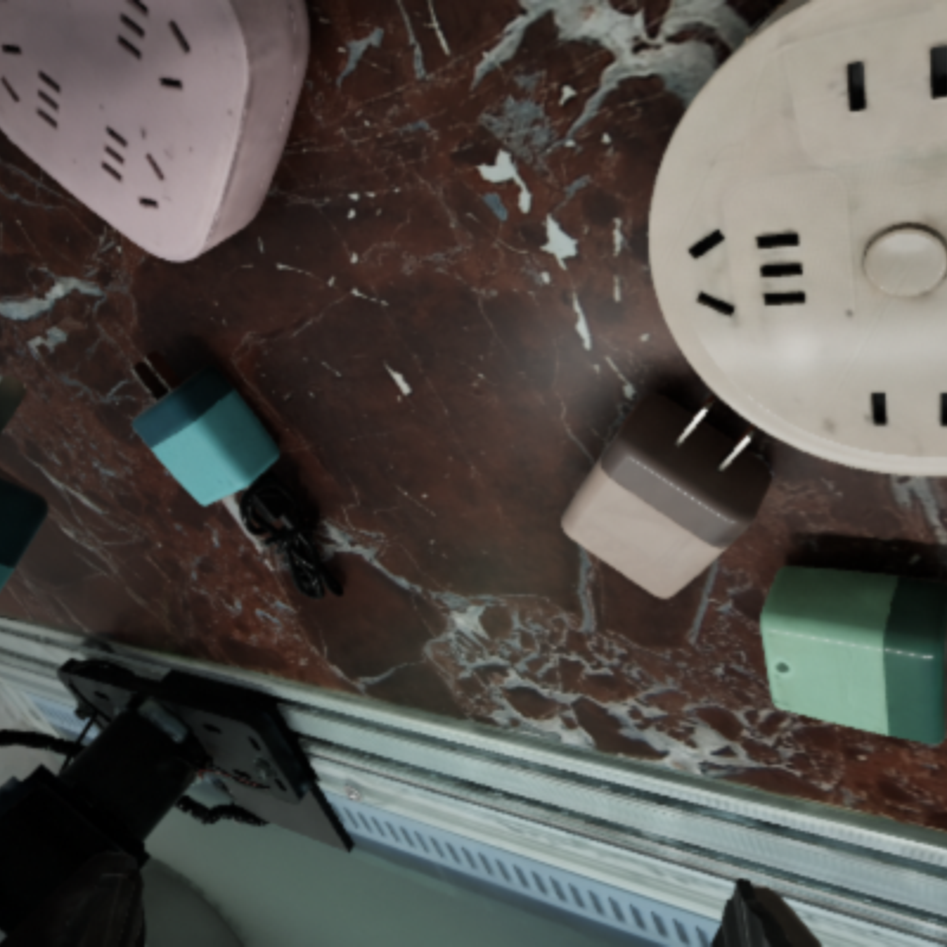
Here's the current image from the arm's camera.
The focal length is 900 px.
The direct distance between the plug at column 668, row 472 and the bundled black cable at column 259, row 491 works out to 0.178 metres.
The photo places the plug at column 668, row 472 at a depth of 0.231 metres.
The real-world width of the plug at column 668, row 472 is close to 0.041 metres.
